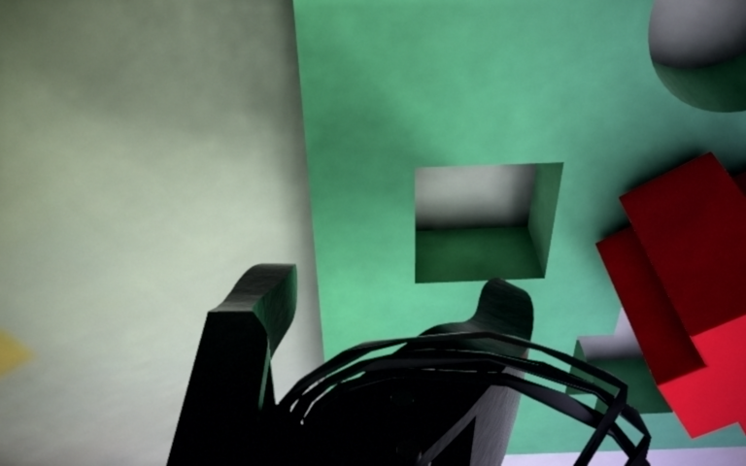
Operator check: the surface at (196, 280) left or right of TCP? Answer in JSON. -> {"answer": "left"}
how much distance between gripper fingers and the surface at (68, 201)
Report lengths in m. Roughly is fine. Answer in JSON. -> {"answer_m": 0.08}
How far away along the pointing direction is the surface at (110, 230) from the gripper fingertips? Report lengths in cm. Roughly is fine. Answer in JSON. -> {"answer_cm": 3}
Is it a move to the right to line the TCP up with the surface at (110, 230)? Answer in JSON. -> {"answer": false}
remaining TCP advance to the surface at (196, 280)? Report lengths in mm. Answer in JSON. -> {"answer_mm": 35}
